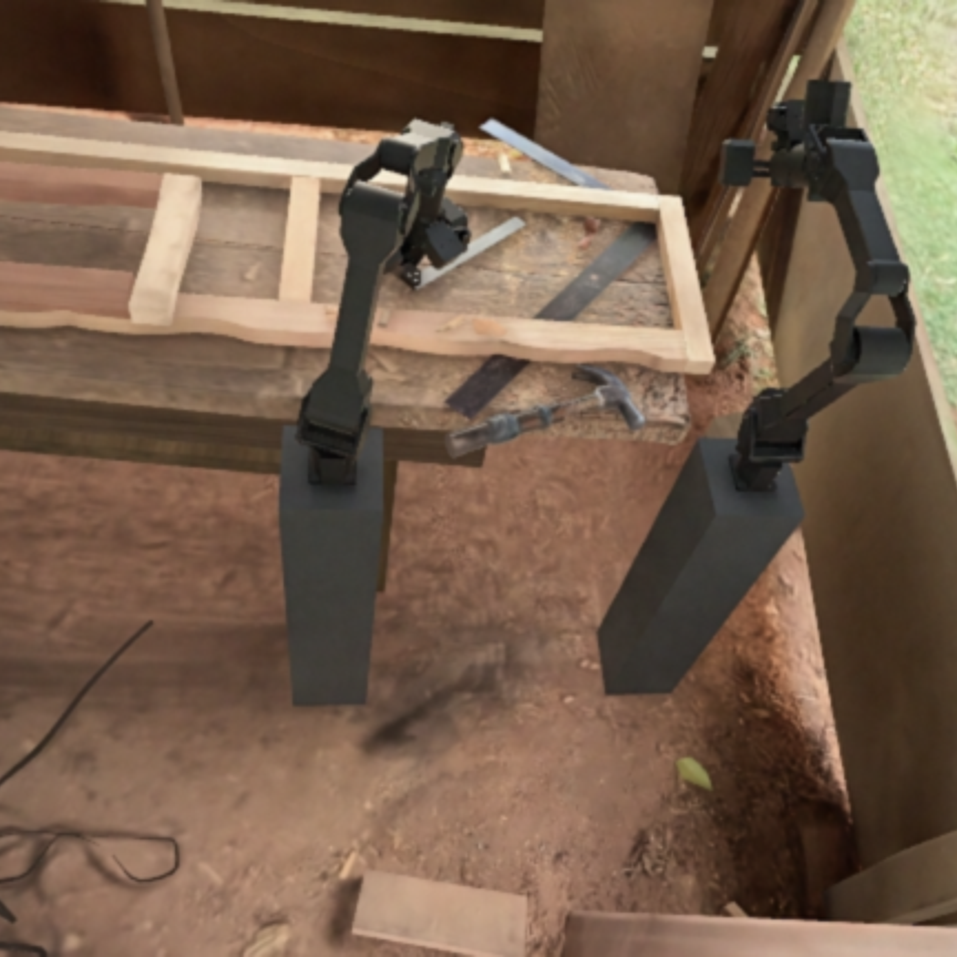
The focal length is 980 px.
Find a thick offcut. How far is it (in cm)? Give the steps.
Position in the image: (424, 907)
Endpoints: (359, 902), (524, 930)
Apparent size = √((524 − 359)² + (930 − 902)²) = 167 px
Real size ≈ 28.8 cm
Depth = focal length × real size ÷ apparent size = 980 × 28.8 ÷ 167 = 169.0 cm
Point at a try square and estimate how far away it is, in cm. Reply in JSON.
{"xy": [413, 278], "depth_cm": 155.8}
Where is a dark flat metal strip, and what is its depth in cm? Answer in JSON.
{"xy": [583, 295], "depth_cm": 162.6}
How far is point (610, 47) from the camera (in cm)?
237.4
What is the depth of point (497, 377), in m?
1.497
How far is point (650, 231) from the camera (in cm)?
174.3
